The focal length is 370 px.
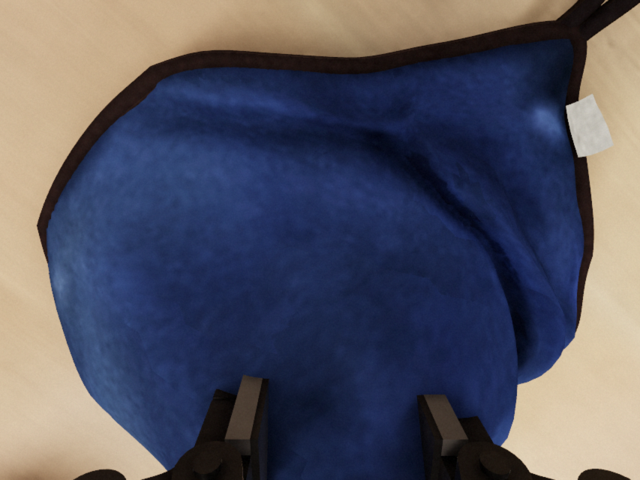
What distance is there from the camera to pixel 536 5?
153 millimetres

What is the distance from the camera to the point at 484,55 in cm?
13.0

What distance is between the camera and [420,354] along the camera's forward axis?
9.0 centimetres

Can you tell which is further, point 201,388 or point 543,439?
point 543,439

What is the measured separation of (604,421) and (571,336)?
0.127 meters

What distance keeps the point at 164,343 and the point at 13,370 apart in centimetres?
14.6

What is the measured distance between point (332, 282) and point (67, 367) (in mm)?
167

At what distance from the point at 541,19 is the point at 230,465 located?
0.190 meters

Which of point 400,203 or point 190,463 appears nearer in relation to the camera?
point 190,463

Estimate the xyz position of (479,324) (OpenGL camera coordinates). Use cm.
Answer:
(4.0, -2.2, -9.6)

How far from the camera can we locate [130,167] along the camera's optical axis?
11.8 cm

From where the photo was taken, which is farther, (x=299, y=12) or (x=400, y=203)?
(x=299, y=12)

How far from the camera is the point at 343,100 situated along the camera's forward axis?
12.8cm

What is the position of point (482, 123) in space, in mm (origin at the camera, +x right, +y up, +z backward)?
(57, 41, -132)

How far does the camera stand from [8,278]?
17.4cm

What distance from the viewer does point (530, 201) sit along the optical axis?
14.0cm

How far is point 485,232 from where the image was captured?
115 mm

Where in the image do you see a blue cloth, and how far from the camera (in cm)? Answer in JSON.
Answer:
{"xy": [410, 239], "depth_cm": 10.7}
